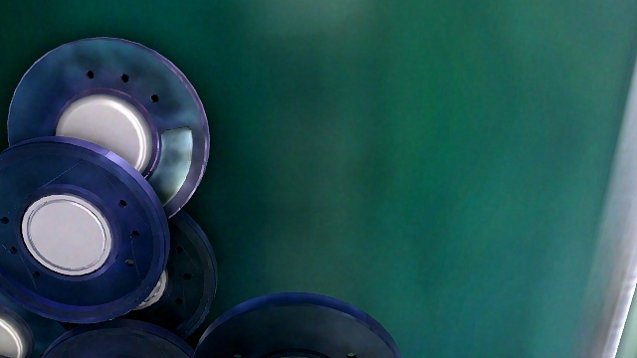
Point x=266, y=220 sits 138 millimeters from the camera.
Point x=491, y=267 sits 144 millimeters from the camera.
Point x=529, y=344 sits 154 millimeters from the camera.
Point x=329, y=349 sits 107 millimeters from the camera.
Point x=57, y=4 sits 118 millimeters from the camera.
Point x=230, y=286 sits 145 millimeters from the camera.
